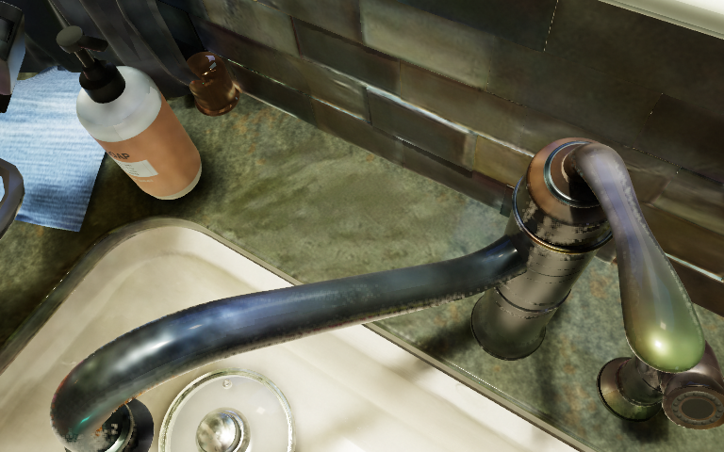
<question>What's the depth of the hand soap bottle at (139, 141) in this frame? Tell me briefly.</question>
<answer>45.0 cm, roughly.</answer>
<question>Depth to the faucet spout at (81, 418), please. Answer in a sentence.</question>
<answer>That's 19.3 cm.</answer>
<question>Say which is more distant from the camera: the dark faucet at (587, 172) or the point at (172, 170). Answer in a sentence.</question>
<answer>I think the point at (172, 170).</answer>
